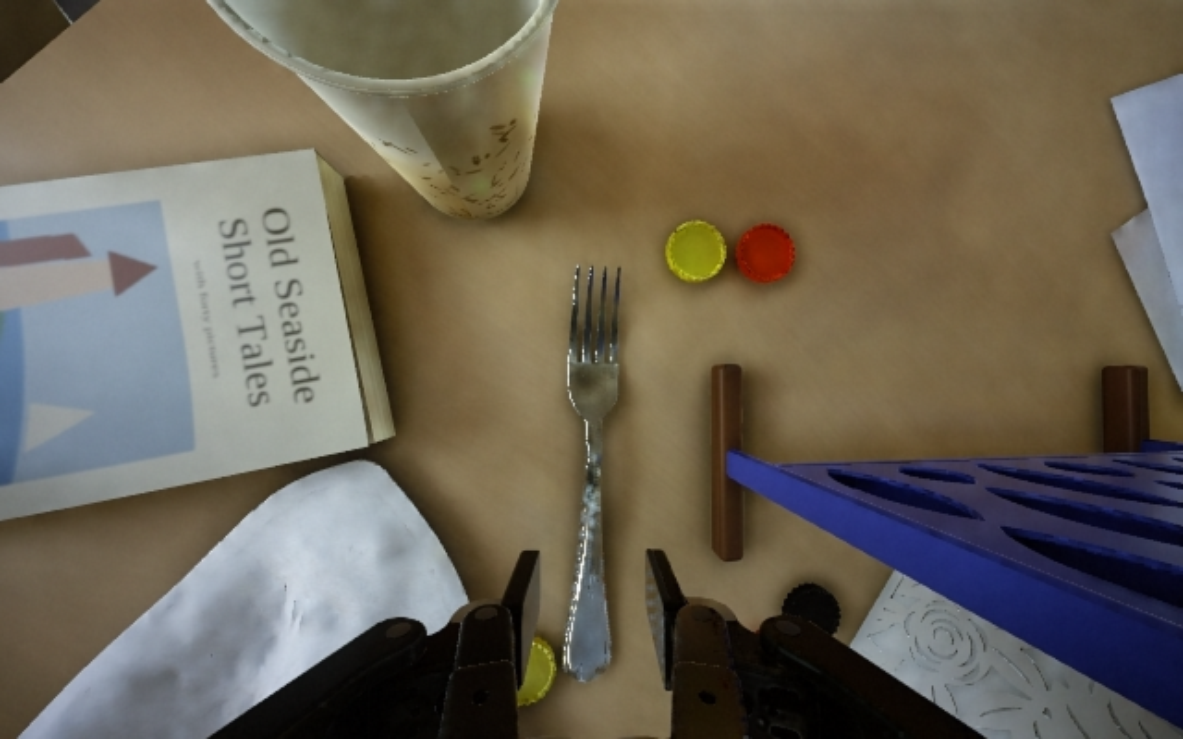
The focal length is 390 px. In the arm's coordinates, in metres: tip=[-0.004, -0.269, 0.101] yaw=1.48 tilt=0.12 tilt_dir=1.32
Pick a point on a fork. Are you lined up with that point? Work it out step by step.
Fork: pixel (594, 381)
Where the gripper would land: (577, 513)
Offset right in the picture ≈ 0.008 m
Offset up in the picture ≈ 0.069 m
Picture right, in the arm's axes = (cos(yaw), sin(yaw)) = (cos(1.48), sin(1.48)) = (0.091, 0.996)
Picture up, in the arm's axes = (-sin(yaw), cos(yaw)) = (-0.996, 0.091)
Move = offset right × picture right + offset up × picture up = 0.008 × (0.091, 0.996) + 0.069 × (-0.996, 0.091) = (-0.068, 0.014) m
New position = tip + move = (-0.004, -0.269) + (-0.068, 0.014) = (-0.072, -0.255) m
Length of the move = √((-0.068)² + 0.014²) = 0.069 m
Lined up (within 0.02 m)? 0.069 ≥ 0.02, so no
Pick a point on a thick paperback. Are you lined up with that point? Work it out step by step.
Thick paperback: pixel (200, 307)
Where the gripper would land: (577, 513)
Offset right in the picture ≈ -0.157 m
Offset up in the picture ≈ 0.099 m
Picture right, in the arm's axes = (cos(yaw), sin(yaw)) = (cos(1.48), sin(1.48)) = (0.091, 0.996)
Picture up, in the arm's axes = (-sin(yaw), cos(yaw)) = (-0.996, 0.091)
Move = offset right × picture right + offset up × picture up = -0.157 × (0.091, 0.996) + 0.099 × (-0.996, 0.091) = (-0.113, -0.147) m
New position = tip + move = (-0.004, -0.269) + (-0.113, -0.147) = (-0.117, -0.416) m
Length of the move = √((-0.113)² + (-0.147)²) = 0.185 m
Lined up (within 0.02 m)? 0.185 ≥ 0.02, so no
